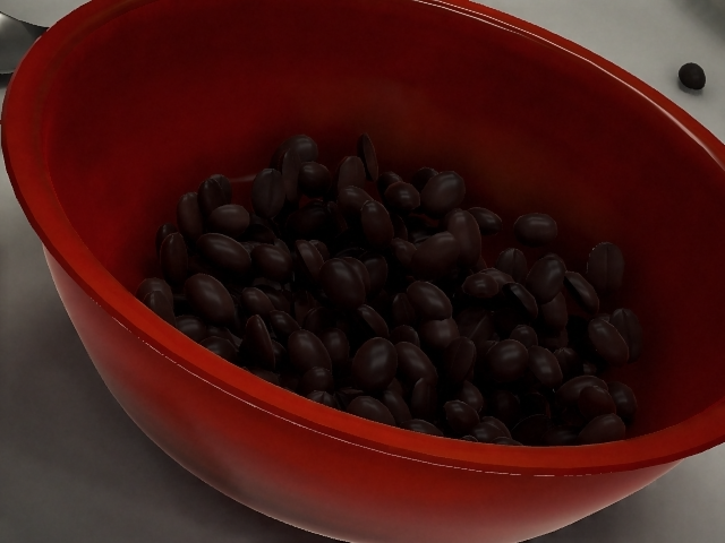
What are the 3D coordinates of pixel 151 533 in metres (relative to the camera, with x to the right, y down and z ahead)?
(-0.040, 0.049, 0.381)

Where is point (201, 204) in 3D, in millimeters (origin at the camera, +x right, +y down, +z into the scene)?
(-34, -14, 429)

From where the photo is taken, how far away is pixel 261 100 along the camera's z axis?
0.455 meters

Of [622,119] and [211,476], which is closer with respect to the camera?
[211,476]

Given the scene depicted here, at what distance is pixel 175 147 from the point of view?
44.2 centimetres

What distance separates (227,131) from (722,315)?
4.60 inches

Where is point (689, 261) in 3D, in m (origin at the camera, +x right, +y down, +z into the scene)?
(0.070, -0.002, 0.434)

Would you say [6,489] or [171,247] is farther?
[171,247]

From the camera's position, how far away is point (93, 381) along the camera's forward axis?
0.411 metres

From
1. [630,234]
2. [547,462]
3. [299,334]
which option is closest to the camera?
[547,462]

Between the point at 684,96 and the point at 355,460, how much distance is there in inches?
10.34

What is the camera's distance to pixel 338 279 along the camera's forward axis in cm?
41.5

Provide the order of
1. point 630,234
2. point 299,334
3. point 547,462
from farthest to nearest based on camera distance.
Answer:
1. point 630,234
2. point 299,334
3. point 547,462

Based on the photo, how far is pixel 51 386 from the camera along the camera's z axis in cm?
40.6

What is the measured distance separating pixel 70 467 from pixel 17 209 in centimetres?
8.3

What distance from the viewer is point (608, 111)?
0.451m

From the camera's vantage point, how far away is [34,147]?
1.219 ft

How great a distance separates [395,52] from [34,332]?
107mm

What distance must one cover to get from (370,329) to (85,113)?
7.4 centimetres

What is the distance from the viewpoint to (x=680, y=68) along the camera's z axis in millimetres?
582

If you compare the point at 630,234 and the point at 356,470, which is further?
the point at 630,234

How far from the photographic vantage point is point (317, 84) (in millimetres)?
459
